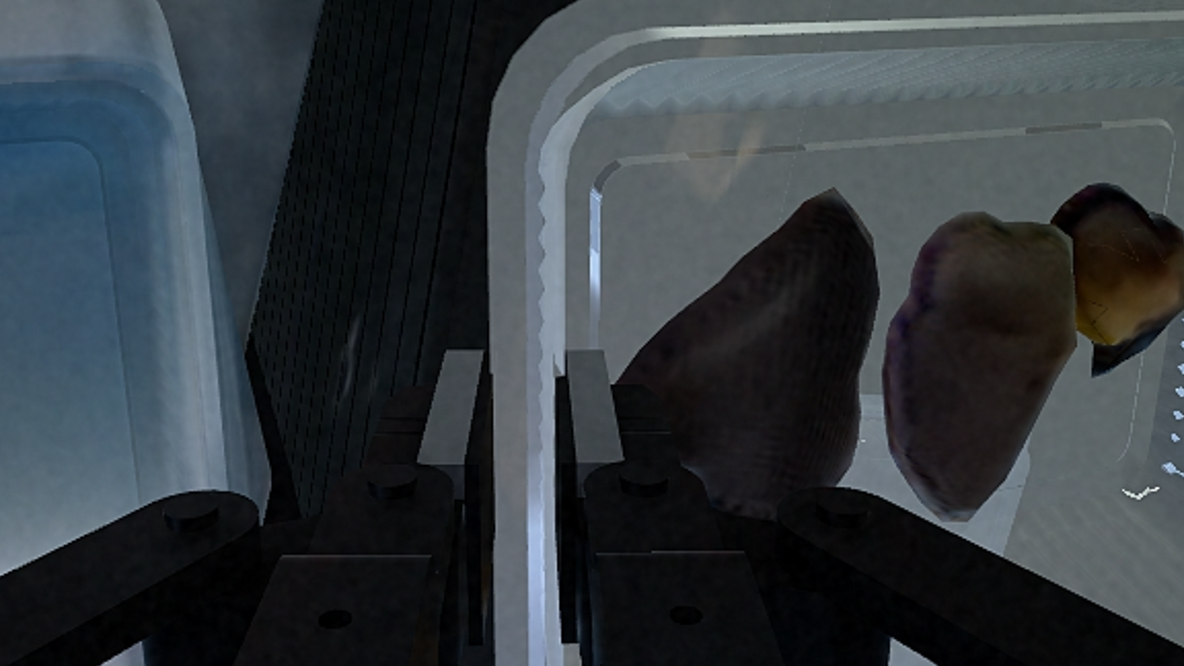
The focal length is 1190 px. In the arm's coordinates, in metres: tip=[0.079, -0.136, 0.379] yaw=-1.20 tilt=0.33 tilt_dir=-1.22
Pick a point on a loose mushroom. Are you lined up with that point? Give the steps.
Loose mushroom: pixel (1123, 315)
Spot straight below the gripper: (269, 97)
Error right in the image ~ 0.119 m
Error up in the image ~ -0.003 m
Image right, in the arm's axes = (cos(yaw), sin(yaw)) = (cos(-1.20), sin(-1.20)) = (0.362, -0.932)
Image up, in the arm's axes = (-sin(yaw), cos(yaw)) = (0.932, 0.362)
Move = error right * image right + error up * image up = 0.119 * (0.362, -0.932) + (-0.003) * (0.932, 0.362) = (0.040, -0.112) m
New position = tip + move = (0.079, -0.136) + (0.040, -0.112) = (0.119, -0.248) m
Length of the move = sqrt(0.040**2 + (-0.112)**2) = 0.119 m
Lined up (within 0.02 m)? 0.119 >= 0.02, so no
